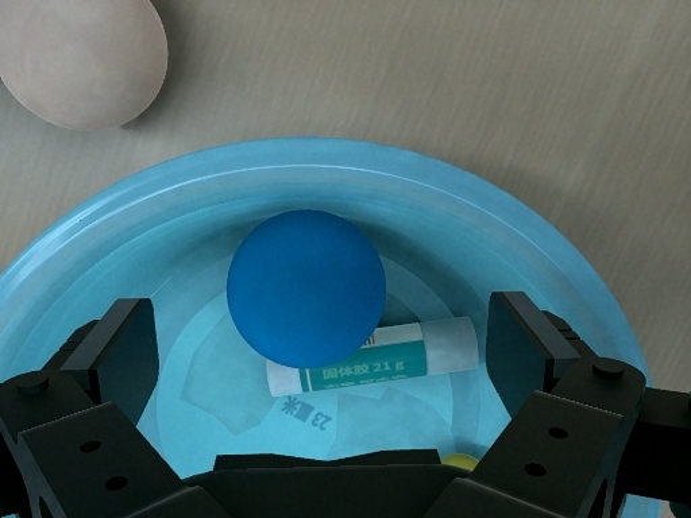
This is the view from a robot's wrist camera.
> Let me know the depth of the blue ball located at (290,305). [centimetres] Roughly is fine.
21 cm
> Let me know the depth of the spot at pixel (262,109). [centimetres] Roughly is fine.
26 cm
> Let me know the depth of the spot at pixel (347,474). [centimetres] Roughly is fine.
8 cm
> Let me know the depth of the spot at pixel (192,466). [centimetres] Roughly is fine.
29 cm
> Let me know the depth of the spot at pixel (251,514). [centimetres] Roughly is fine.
7 cm
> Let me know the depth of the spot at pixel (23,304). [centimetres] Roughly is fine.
19 cm
